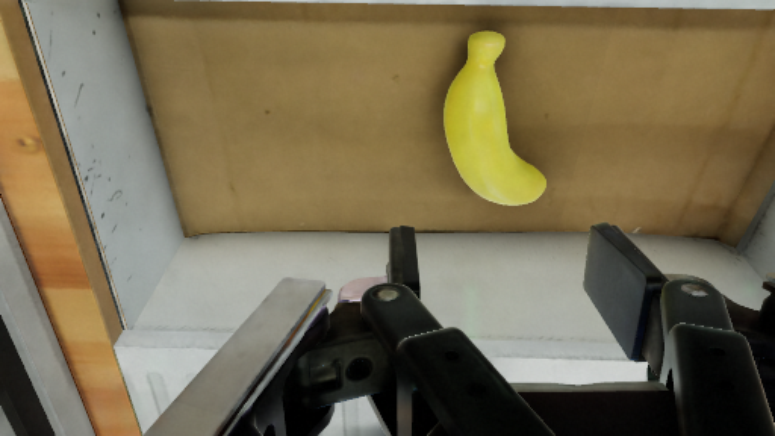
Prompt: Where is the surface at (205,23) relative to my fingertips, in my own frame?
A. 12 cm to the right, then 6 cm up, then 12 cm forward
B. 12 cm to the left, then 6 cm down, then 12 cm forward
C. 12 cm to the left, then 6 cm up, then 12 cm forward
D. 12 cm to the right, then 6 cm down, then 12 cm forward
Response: C. 12 cm to the left, then 6 cm up, then 12 cm forward

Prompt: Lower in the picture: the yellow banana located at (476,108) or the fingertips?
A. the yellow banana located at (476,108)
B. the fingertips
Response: B. the fingertips

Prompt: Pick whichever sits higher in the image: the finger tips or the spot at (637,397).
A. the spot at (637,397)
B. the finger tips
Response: B. the finger tips

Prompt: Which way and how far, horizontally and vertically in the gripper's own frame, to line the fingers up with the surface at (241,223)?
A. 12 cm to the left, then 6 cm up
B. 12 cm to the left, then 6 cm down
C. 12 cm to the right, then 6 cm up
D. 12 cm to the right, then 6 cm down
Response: B. 12 cm to the left, then 6 cm down

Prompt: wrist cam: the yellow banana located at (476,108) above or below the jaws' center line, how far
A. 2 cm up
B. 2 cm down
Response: A. 2 cm up

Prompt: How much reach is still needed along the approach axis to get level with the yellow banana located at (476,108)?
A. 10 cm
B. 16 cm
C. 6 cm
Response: A. 10 cm

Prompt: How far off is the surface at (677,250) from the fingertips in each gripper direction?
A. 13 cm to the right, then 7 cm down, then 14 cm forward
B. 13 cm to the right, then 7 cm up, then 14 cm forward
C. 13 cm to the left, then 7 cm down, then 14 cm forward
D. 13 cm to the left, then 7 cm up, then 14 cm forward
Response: A. 13 cm to the right, then 7 cm down, then 14 cm forward

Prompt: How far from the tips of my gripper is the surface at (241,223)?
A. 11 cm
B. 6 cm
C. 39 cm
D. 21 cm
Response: D. 21 cm

